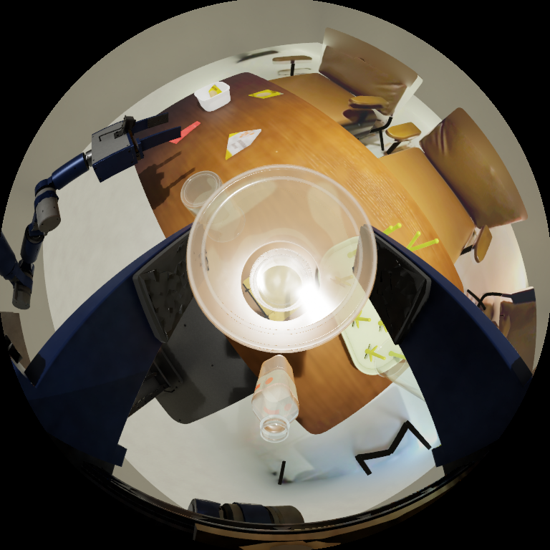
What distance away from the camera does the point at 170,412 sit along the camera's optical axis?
59.0cm

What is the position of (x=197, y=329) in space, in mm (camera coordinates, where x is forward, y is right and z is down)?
(630, -279, 197)

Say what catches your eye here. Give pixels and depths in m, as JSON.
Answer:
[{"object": "white plastic bin", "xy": [220, 100], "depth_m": 0.431}, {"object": "clear plastic cup", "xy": [300, 290], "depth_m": 0.062}, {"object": "clear plastic bottle", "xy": [268, 392], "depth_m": 0.213}]

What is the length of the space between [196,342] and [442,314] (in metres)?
0.715

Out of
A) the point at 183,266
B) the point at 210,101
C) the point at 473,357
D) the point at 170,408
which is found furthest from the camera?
the point at 170,408

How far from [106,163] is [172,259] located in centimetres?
34.3

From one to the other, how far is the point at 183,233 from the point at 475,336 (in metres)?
0.095

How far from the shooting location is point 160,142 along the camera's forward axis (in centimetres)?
26.5

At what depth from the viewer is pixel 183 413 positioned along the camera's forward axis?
0.590 m

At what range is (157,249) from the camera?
0.053 m

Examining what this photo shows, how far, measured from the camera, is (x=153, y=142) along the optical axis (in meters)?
0.251

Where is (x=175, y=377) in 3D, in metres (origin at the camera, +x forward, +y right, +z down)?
(0.595, -0.385, 0.394)

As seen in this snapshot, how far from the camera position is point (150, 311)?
0.045m

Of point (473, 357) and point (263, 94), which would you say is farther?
point (263, 94)

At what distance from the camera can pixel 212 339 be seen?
0.625 m

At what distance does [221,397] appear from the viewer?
59.9cm

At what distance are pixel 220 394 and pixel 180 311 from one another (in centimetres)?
71.1

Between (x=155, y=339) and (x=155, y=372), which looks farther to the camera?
(x=155, y=372)
